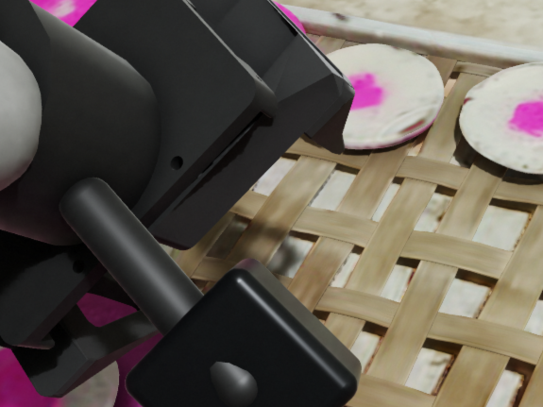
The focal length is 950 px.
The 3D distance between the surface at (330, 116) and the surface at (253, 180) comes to 0.029 meters.
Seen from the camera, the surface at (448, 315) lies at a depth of 0.412 meters.
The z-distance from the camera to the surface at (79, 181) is 0.242 meters.
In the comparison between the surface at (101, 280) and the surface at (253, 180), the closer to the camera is the surface at (253, 180).
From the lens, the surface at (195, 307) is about 0.224 meters away.
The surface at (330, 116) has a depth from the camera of 0.278 meters.
